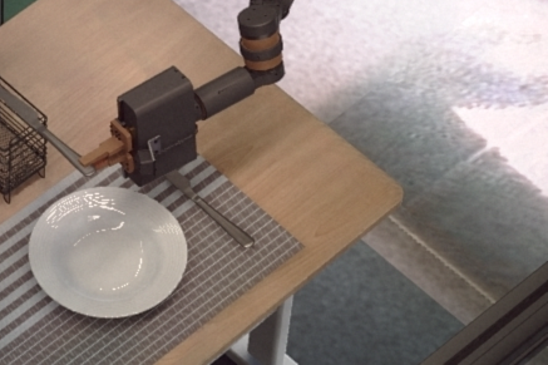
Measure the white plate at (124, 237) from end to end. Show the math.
Physical size ≈ 20.9 cm
Edge pixels: (28, 252), (186, 252)
Size in the image = 186 - 28 = 158 px
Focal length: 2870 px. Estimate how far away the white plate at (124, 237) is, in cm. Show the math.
Distance from the camera = focal length × physical size / size in the image = 2870 × 20.9 / 158 = 379.6 cm
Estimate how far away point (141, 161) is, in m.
3.61
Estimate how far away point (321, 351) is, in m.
4.51
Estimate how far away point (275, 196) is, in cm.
392.1
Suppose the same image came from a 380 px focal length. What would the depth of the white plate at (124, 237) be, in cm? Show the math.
Distance from the camera = focal length × physical size / size in the image = 380 × 20.9 / 158 = 50.3 cm
